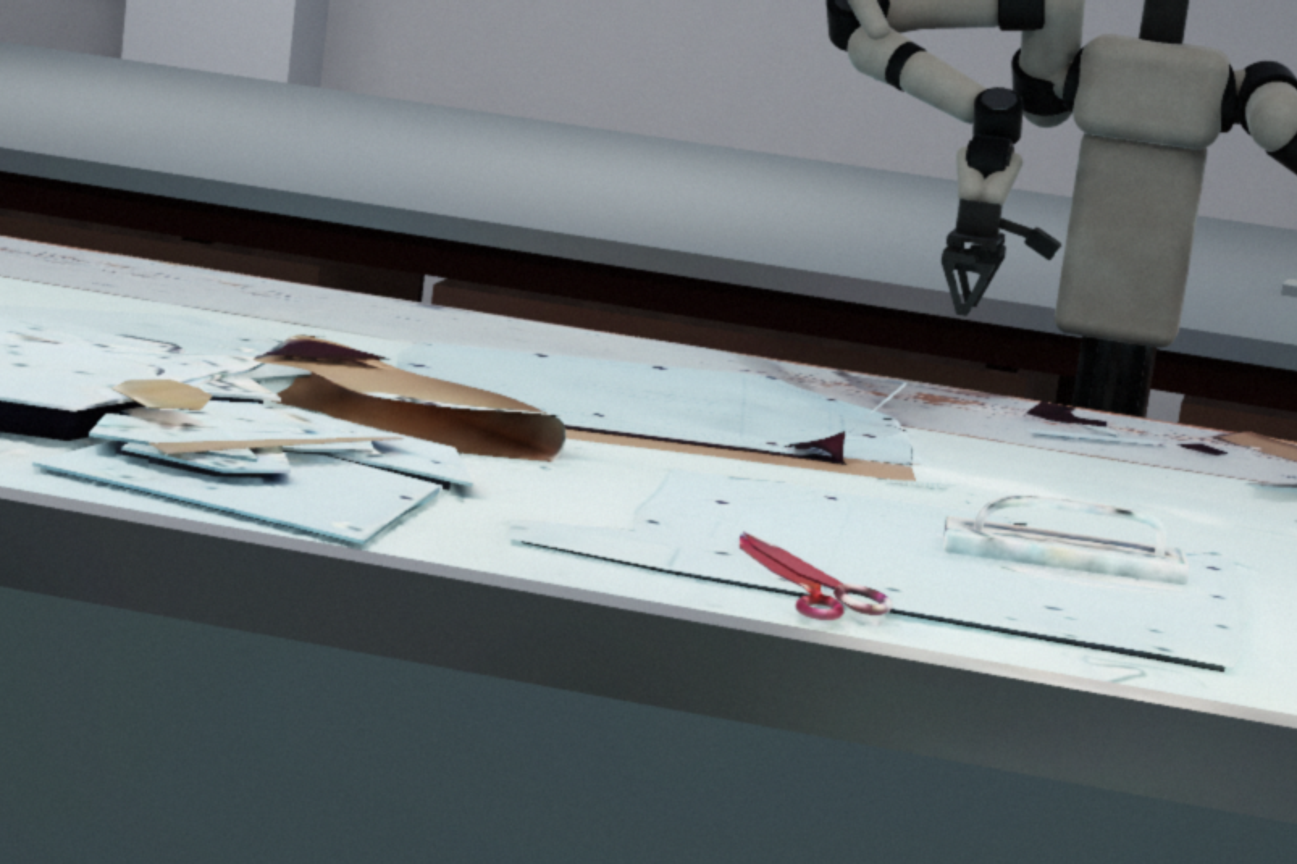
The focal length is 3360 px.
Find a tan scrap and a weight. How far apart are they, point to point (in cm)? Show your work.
Tan scrap: pixel (146, 394), depth ≈ 365.4 cm
Weight: pixel (1170, 564), depth ≈ 354.8 cm
Gap in the image plane ≈ 111.0 cm
Depth gap = 365.4 - 354.8 = 10.6 cm
Total distance = √(gap in the image plane² + depth gap²) = √(111.0² + 10.6²) = 111.5 cm
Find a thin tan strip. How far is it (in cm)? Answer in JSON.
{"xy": [173, 449], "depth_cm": 349.2}
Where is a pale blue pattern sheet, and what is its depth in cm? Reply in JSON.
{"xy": [587, 402], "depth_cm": 415.2}
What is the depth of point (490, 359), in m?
4.357
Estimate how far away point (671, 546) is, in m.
3.451
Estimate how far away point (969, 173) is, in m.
4.366
